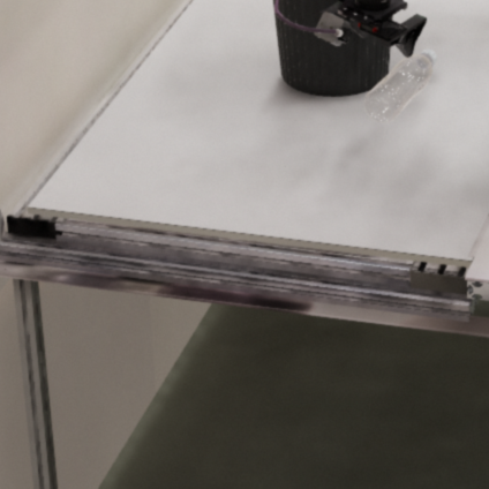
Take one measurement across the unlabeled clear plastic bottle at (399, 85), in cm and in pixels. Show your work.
Actual span ≈ 5.8 cm
Endpoints: (388, 73), (412, 98)
Apparent span = √((412 − 388)² + (98 − 73)²) = 35 px
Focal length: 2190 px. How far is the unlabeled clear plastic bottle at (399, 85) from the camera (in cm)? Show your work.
Depth = focal length × actual span ÷ apparent span = 2190 × 5.8 ÷ 35 = 362.9 cm
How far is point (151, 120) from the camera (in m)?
3.63
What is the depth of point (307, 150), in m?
3.54
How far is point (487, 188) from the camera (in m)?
3.42
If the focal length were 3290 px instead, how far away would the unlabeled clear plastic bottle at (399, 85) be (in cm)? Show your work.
Depth = focal length × actual span ÷ apparent span = 3290 × 5.8 ÷ 35 = 545.2 cm
